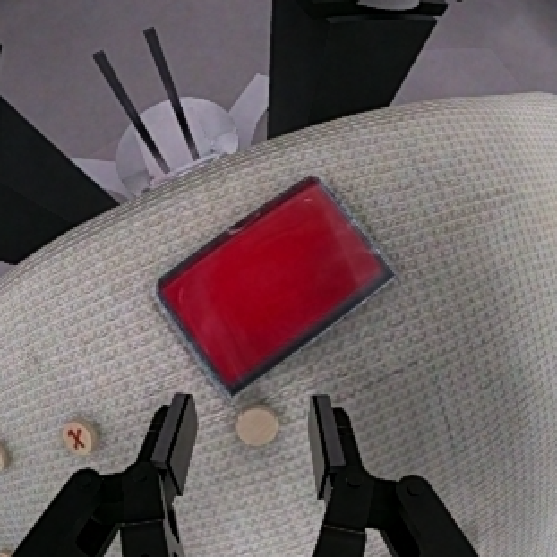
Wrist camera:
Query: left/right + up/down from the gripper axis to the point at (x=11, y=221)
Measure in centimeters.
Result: Left 31.5 cm / up 5.7 cm
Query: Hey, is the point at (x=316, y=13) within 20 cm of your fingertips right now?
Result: Nope
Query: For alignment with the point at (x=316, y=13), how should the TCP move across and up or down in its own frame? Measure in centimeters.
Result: Right 5.0 cm / up 24.5 cm
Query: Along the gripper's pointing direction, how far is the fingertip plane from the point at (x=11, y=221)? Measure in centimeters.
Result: 22.5 cm
